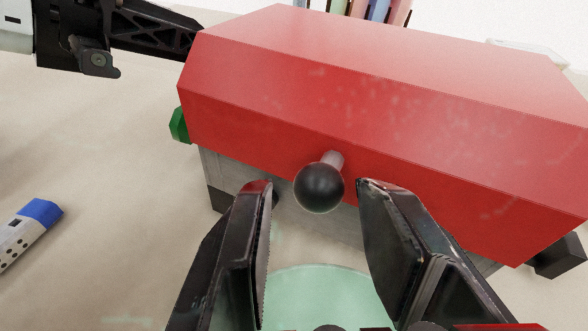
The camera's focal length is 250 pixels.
Lateral shift needed to align the end effector with the spot at (179, 216)?
1: 10.4 cm right 2: 10.4 cm left
2
What two moves in the plane normal to the approach direction would put the TCP in line with the perforated grey tube?
1: 19.8 cm left, 7.0 cm up 2: 19.8 cm right, 7.0 cm up 3: 19.8 cm left, 7.0 cm down 4: 19.8 cm right, 7.0 cm down
3
Tell me the sideways offset of the spot at (150, 315) relative to the end effector.
1: 9.9 cm left 2: 9.9 cm right
1
Compute the lateral displacement of the spot at (559, 241) from the center of the fingertips.
1: 17.8 cm left 2: 17.8 cm right
2
if the hand moves 8 cm straight ahead, does it still fall short of the spot at (559, 241)
1: No 2: Yes
1
